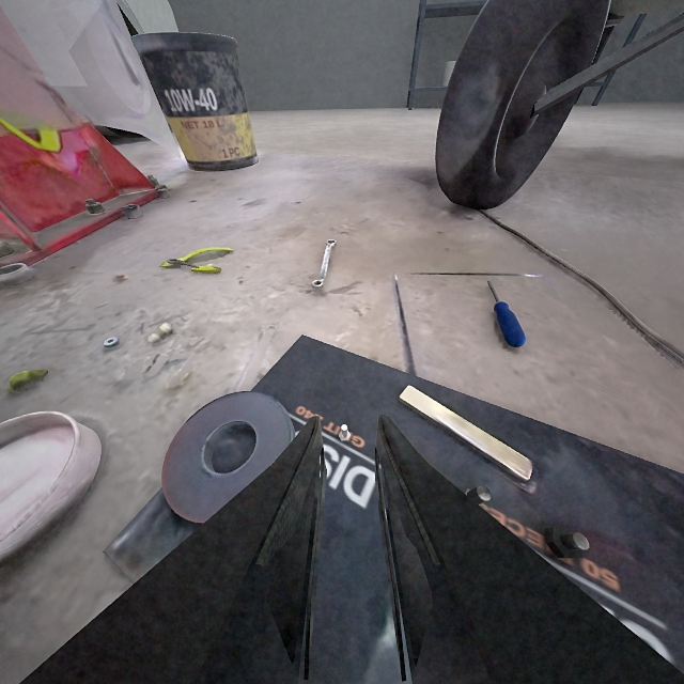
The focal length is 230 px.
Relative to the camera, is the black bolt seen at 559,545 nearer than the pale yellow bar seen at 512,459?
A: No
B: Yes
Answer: B: Yes
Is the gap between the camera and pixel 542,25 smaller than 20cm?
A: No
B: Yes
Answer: A: No
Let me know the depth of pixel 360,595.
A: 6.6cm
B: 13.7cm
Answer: B: 13.7cm
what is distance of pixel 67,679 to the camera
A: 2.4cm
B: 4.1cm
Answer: A: 2.4cm
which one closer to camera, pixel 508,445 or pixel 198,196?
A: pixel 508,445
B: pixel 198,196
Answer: A: pixel 508,445
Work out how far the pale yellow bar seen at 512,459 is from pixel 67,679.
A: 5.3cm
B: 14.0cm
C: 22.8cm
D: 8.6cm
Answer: C: 22.8cm
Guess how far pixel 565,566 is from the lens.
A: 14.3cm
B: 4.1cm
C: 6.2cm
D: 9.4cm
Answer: A: 14.3cm
